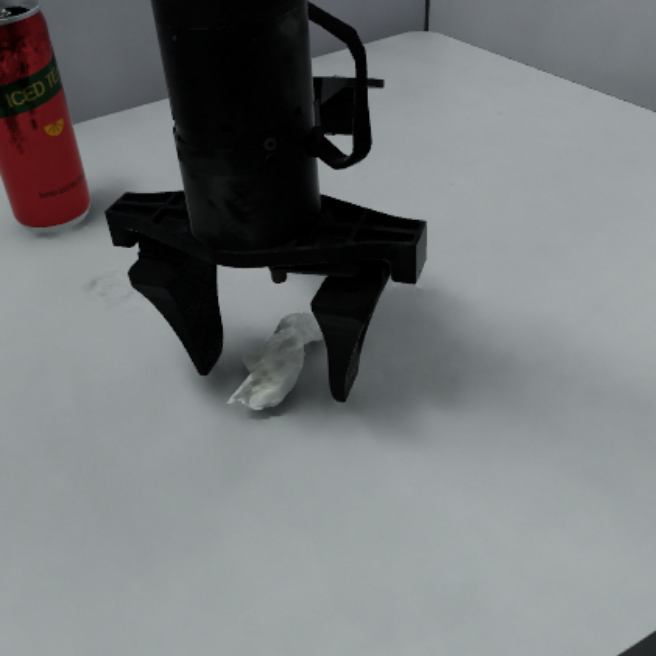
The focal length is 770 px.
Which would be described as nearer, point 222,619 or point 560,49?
point 222,619

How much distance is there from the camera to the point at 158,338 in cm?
42.7

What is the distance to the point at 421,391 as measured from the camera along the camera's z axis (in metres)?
0.39

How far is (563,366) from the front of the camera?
1.307 feet

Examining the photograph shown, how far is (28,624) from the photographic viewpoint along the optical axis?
29.1 cm

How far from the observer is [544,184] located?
546mm

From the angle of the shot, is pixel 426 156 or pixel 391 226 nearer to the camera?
pixel 391 226

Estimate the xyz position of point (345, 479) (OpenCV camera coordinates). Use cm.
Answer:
(0.7, 6.7, 34.4)

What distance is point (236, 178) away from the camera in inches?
11.42

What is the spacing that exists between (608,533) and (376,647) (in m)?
0.11

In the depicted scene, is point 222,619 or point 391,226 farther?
point 391,226

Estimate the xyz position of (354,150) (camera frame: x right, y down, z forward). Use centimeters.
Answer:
(0.9, -6.4, 27.9)

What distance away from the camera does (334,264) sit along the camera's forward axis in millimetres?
319

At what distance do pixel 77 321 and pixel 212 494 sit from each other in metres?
0.16

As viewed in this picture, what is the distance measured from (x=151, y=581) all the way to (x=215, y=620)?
3.2 centimetres

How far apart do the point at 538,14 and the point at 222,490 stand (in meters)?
0.55

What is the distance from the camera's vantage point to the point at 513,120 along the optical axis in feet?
2.07
